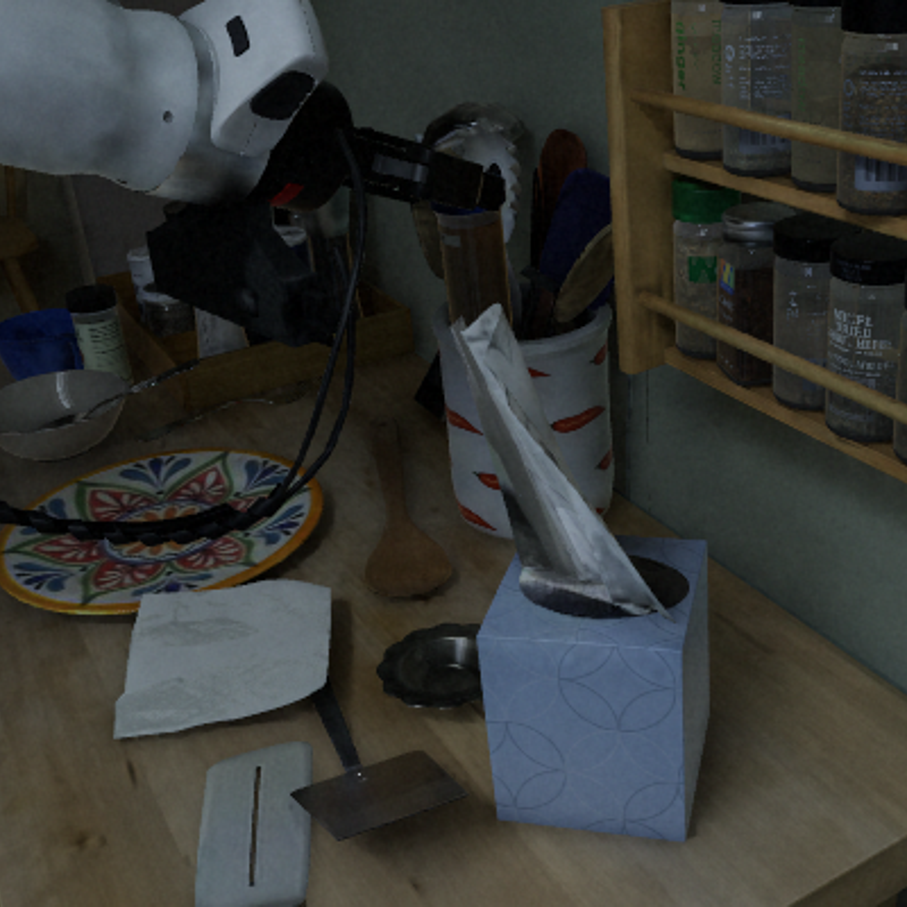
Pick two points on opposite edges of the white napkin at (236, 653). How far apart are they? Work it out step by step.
Physical span ≈ 14.2 cm
Edge pixels: (127, 667), (328, 643)
Apparent span = sqrt((328 - 127)^2 + (667 - 643)^2) = 202 px
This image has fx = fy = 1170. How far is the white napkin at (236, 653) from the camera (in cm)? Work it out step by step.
Depth = focal length * physical span / apparent span = 1170 * 14.2 / 202 = 82.2 cm
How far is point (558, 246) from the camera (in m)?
0.932
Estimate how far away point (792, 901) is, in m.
0.624
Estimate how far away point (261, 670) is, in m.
0.793
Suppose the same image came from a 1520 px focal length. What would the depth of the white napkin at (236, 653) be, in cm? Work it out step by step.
Depth = focal length * physical span / apparent span = 1520 * 14.2 / 202 = 106.9 cm
